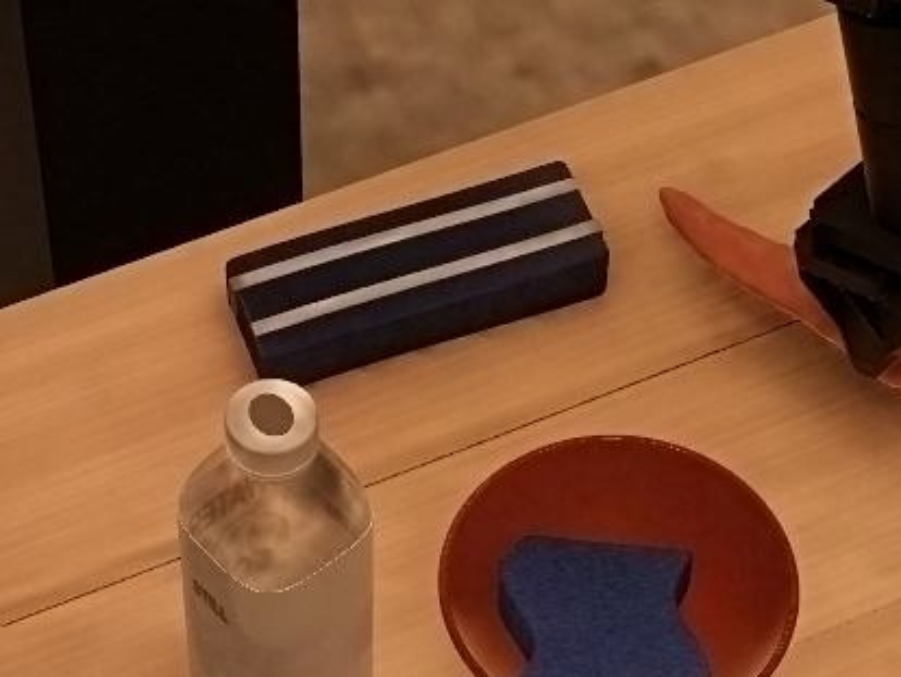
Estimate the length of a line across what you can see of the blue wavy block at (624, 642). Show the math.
Actual size ~ 8.0 cm
Edges: (507, 630), (702, 650)
Apparent size = sqrt((702 - 507)**2 + (650 - 630)**2) = 196 px
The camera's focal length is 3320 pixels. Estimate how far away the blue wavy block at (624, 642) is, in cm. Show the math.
Distance = focal length * actual size / apparent size = 3320 * 8.0 / 196 = 135.5 cm
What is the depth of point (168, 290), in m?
1.46
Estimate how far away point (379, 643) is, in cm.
136.1
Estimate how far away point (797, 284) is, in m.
1.44
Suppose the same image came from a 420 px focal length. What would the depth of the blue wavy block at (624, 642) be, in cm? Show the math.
Distance = focal length * actual size / apparent size = 420 * 8.0 / 196 = 17.1 cm
